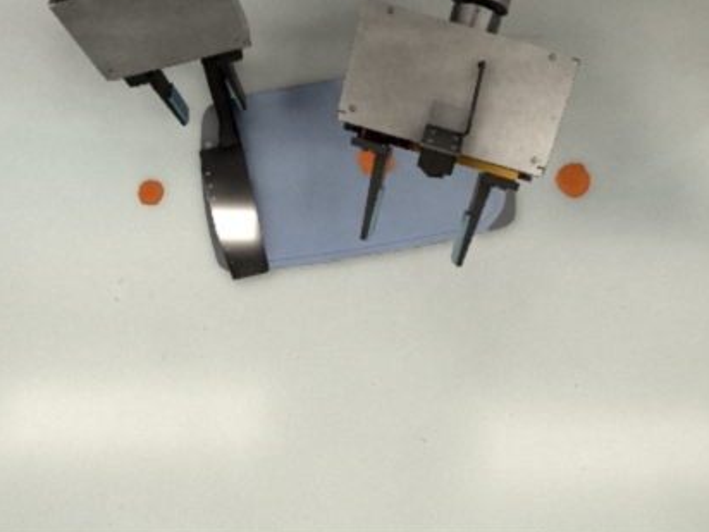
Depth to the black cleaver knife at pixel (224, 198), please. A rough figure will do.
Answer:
roughly 65 centimeters
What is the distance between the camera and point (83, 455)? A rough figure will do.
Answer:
roughly 64 centimeters
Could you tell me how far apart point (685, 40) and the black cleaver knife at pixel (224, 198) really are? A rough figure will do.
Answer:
roughly 66 centimeters
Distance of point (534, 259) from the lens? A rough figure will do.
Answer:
roughly 59 centimeters
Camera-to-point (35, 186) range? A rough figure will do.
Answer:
roughly 69 centimeters
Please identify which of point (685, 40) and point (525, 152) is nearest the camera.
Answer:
point (525, 152)
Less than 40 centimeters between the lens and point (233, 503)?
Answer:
no
